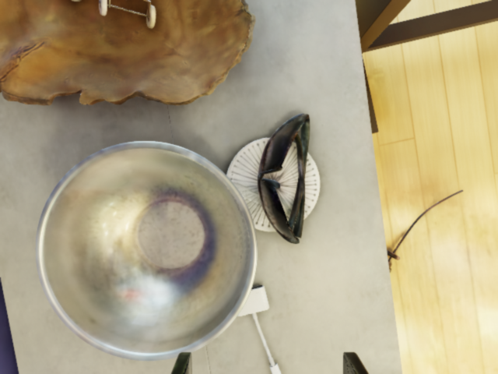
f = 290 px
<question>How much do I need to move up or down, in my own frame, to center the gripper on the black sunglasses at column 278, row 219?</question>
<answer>According to the wrist camera, the black sunglasses at column 278, row 219 sit relative to the claw's center line at 6.4 cm up.</answer>
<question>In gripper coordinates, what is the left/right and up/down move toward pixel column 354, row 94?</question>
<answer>The in-plane displacement from the gripper axis to pixel column 354, row 94 amounts to 10.7 cm to the right and 19.7 cm up.</answer>
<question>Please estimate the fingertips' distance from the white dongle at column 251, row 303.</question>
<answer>Right now, the white dongle at column 251, row 303 is 14.9 cm from the gripper tips.</answer>
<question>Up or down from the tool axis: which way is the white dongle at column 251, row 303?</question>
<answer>For pointing at the white dongle at column 251, row 303, the required vertical shift in the gripper's frame is down.</answer>
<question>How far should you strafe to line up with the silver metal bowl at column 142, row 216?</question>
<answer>The left/right gap between the gripper fingers and the silver metal bowl at column 142, row 216 measures 13.2 cm to the left.</answer>
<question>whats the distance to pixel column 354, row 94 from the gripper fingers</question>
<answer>From the end effector fingertips to pixel column 354, row 94 it is 27.1 cm.</answer>
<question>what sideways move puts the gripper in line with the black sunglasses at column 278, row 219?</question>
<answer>The left/right gap between the gripper fingers and the black sunglasses at column 278, row 219 measures 2.0 cm to the right.</answer>
